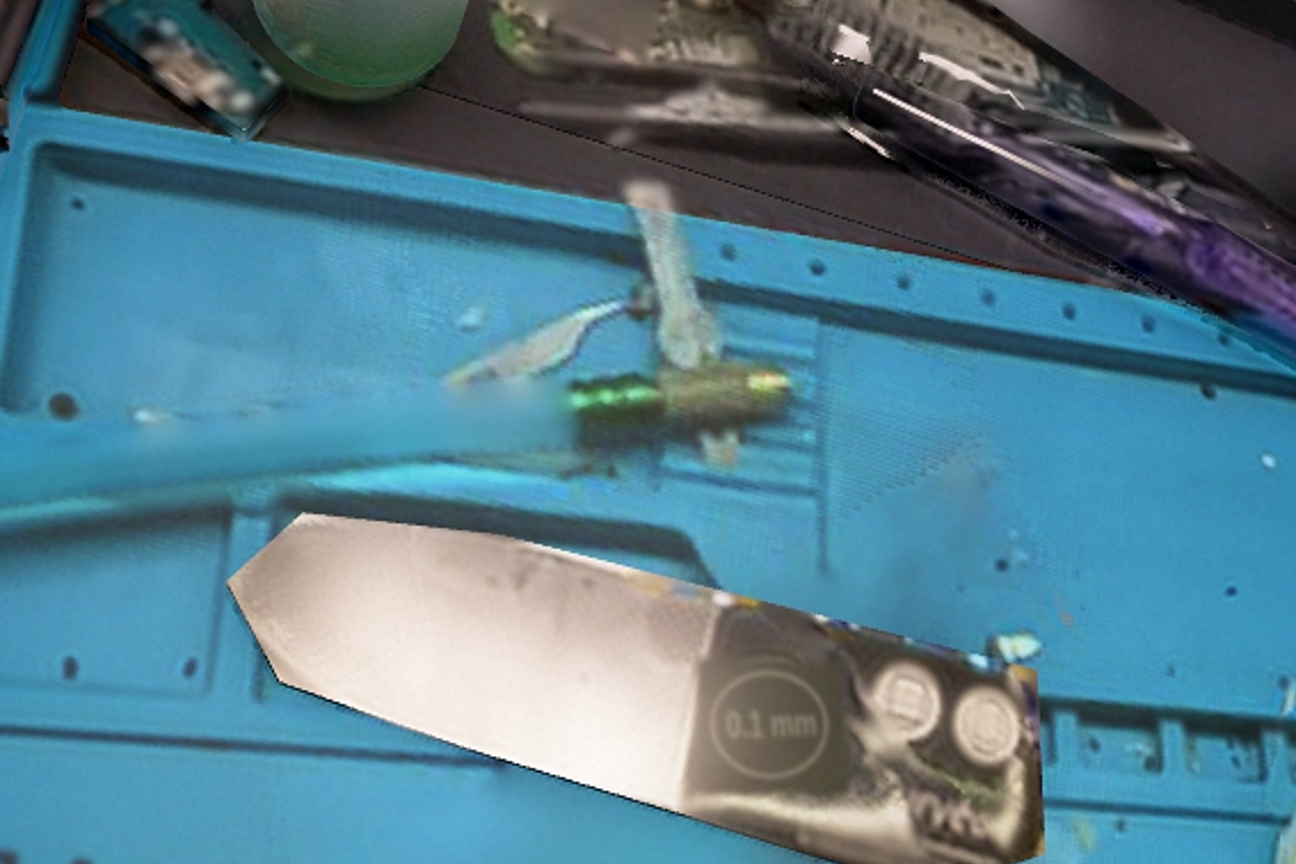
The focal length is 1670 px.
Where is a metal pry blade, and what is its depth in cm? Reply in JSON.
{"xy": [648, 654], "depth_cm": 23.9}
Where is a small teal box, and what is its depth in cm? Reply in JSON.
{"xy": [142, 17], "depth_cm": 24.3}
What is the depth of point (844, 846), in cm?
23.9
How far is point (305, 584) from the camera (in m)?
0.226
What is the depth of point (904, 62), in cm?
28.5
